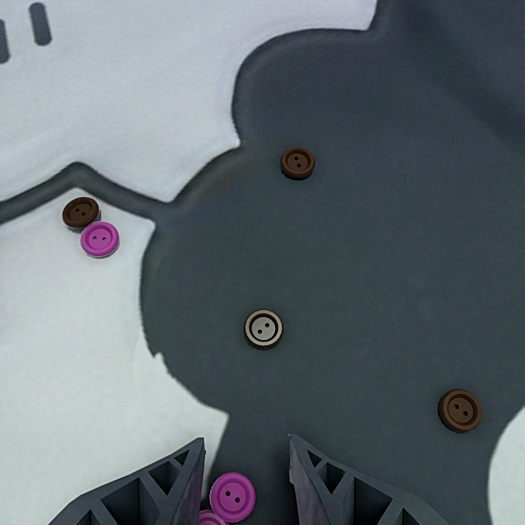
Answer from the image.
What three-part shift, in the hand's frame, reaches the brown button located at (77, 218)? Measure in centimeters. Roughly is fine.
5 left, then 5 up, then 5 forward
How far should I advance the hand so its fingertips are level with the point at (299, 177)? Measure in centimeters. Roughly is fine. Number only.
6
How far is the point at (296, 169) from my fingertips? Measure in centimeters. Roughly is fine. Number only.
9
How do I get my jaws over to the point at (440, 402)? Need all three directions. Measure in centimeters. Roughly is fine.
5 right, then 1 up, then 2 forward
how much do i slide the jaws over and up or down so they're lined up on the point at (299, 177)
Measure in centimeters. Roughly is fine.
2 right, then 7 up
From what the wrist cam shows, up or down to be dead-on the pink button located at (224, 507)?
down
